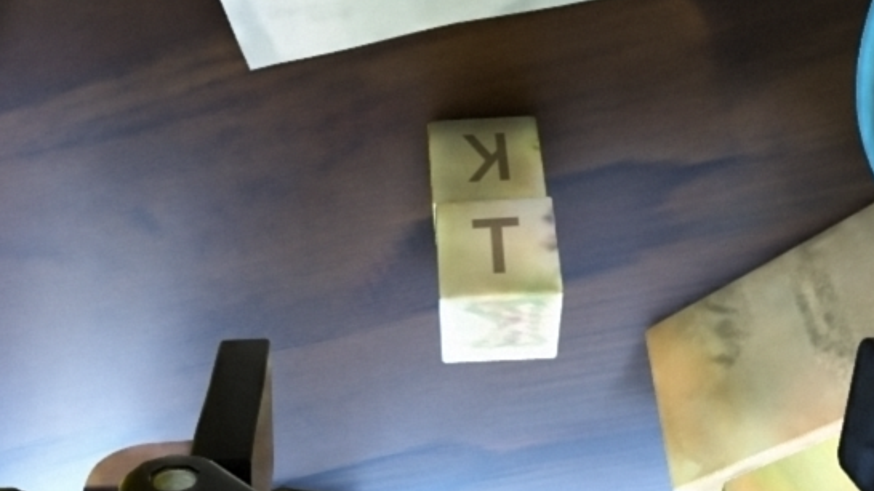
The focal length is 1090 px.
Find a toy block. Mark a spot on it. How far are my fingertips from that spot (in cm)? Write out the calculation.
Where the fingertips would meet: at (542, 360), depth ≈ 17.4 cm
Toy block: at (481, 314), depth ≈ 26.7 cm
Forward = object depth - fingertip depth = 26.7 - 17.4 = 9.3 cm
Right of the fingertips ≈ 0.1 cm
Down from the fingertips ≈ -0.8 cm
Straight-line distance = √(forward² + right² + down²) = √(9.3² + 0.1² + (-0.8)²) = 9.3 cm
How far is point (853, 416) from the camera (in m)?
0.160
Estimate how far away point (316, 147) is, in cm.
30.7
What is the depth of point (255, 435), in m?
0.130
